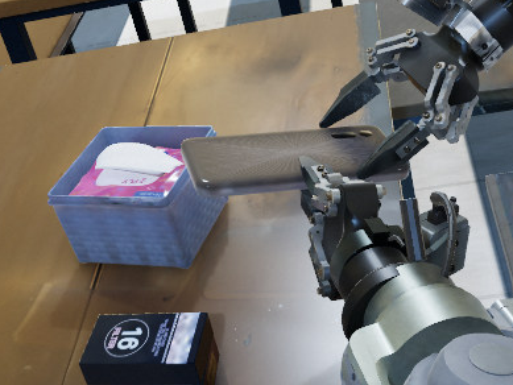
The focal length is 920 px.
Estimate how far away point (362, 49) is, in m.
1.20
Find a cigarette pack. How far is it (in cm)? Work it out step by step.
Position in the image: (106, 361)
Edges: (84, 348), (209, 348)
Span in the image = 209 - 84 = 125 px
True span ~ 10.0 cm
Depth = focal length * true span / span in the image = 920 * 10.0 / 125 = 73.6 cm
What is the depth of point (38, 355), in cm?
81.5
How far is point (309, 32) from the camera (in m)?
1.28
